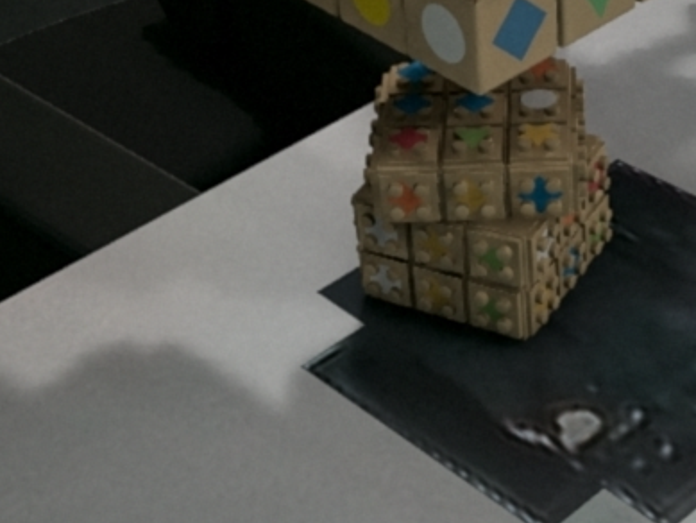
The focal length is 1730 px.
Determine whether the spot at column 188, row 321 or the spot at column 675, row 4 is closer to the camera.

spot at column 188, row 321

Determine whether the spot at column 305, row 421 or the spot at column 267, row 102 is closer to the camera.

spot at column 305, row 421

Determine whether the spot at column 314, row 90 or the spot at column 602, row 94 is closer to the camera.

spot at column 602, row 94

Camera-to-spot at column 226, row 147 range? Report lengths in metres.

1.232

Estimate how far the spot at column 675, row 4 lies from the spot at column 314, row 90 in the physical scene. Report lengths in metres.

0.503

